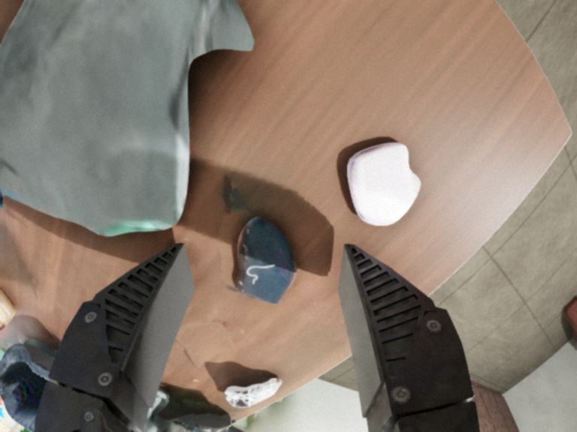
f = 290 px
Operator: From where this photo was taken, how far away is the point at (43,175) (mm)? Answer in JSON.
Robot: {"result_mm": 92}
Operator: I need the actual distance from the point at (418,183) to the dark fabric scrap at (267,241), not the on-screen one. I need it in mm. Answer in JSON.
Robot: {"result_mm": 68}
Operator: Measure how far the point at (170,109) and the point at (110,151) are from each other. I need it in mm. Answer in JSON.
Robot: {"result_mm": 32}
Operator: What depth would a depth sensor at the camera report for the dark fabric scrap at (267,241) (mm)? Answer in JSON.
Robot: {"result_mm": 123}
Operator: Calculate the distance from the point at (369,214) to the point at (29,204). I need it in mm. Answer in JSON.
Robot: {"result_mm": 155}
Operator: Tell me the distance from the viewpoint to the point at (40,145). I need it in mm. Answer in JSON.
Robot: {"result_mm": 85}
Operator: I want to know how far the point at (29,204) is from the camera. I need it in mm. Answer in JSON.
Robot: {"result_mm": 96}
